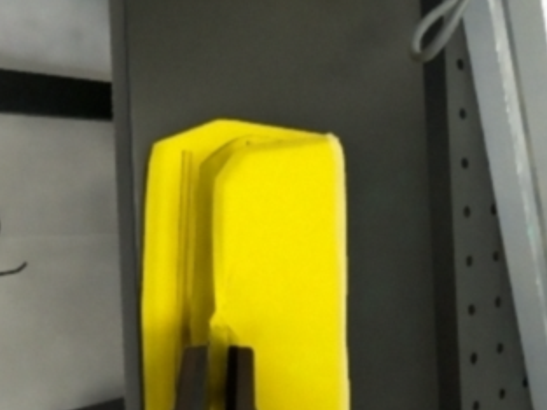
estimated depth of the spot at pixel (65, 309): 81.6 centimetres
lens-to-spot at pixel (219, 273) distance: 14.5 centimetres
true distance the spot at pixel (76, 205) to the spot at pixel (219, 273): 76.6 centimetres
